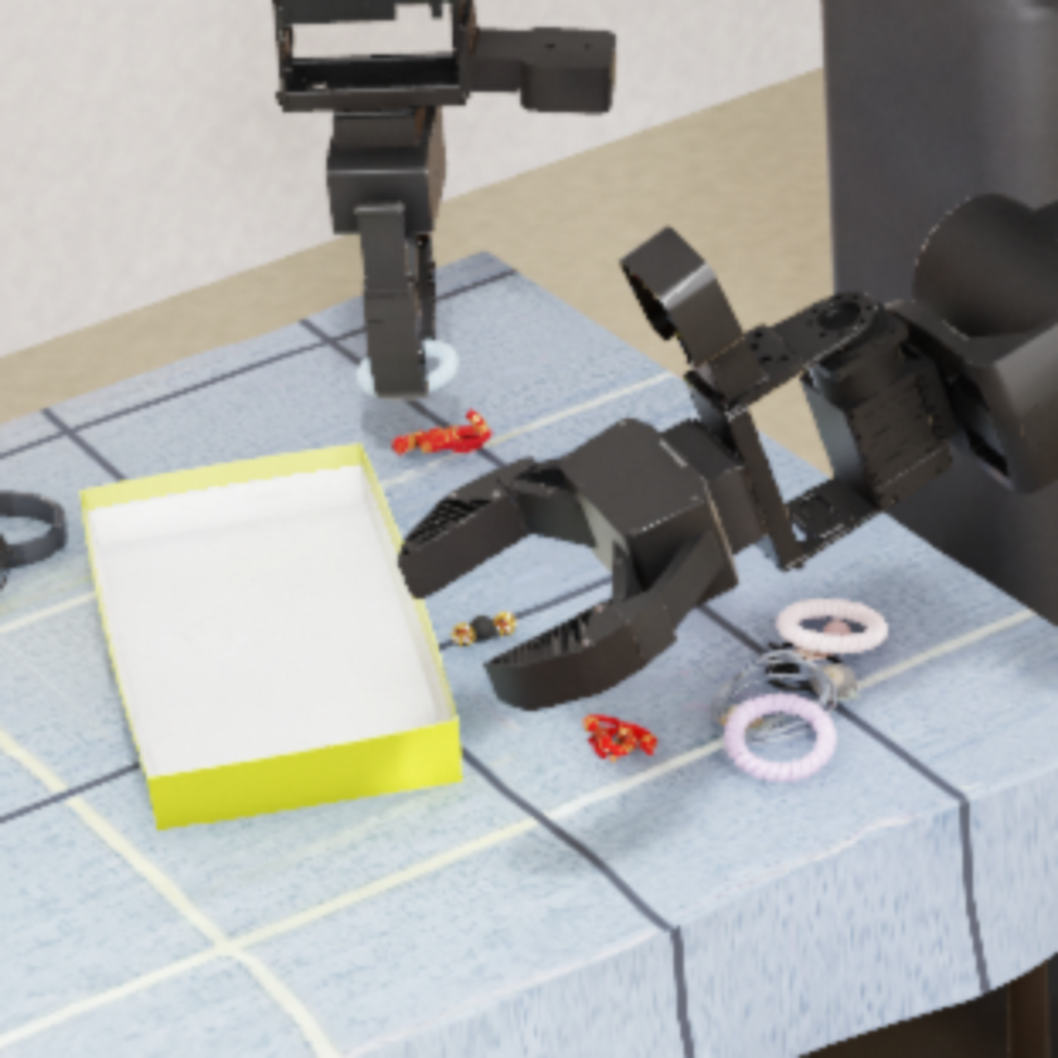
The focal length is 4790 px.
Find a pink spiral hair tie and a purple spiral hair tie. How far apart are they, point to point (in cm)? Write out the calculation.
Pink spiral hair tie: pixel (831, 644), depth ~ 238.6 cm
Purple spiral hair tie: pixel (794, 702), depth ~ 233.6 cm
Offset in the image plane ~ 3.6 cm
Depth offset = 238.6 - 233.6 = 5.0 cm
Distance = sqrt(offset in the image plane**2 + depth offset**2) = sqrt(3.6**2 + 5.0**2) = 6.2 cm
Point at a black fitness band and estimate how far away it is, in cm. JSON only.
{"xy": [42, 549], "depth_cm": 254.9}
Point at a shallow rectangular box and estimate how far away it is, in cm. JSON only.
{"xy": [253, 597], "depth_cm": 250.2}
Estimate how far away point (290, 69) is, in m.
2.516
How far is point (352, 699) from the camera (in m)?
2.408
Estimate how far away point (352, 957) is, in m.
2.217
